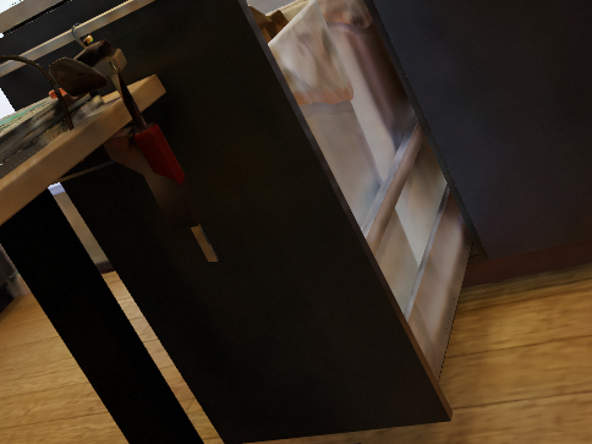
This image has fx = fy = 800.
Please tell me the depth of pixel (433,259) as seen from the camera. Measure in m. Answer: 1.37
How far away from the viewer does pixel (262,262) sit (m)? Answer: 1.15
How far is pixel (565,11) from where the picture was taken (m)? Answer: 1.26
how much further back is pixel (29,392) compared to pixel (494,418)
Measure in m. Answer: 0.91
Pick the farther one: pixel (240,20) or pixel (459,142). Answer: pixel (459,142)
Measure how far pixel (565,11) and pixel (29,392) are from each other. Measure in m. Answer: 1.72
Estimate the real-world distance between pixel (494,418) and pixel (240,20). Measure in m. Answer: 0.77
